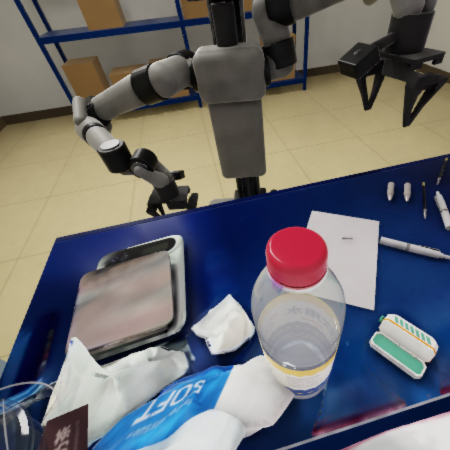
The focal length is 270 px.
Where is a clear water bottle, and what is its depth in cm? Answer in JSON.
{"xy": [303, 325], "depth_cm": 14.7}
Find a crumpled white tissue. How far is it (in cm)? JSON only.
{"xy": [227, 315], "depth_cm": 33.5}
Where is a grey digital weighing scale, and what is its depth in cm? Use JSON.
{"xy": [103, 318], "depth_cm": 33.5}
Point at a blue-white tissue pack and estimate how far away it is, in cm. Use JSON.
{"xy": [186, 407], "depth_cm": 22.2}
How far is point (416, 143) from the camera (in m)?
2.07
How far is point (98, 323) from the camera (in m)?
0.33
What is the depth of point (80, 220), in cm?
169.0
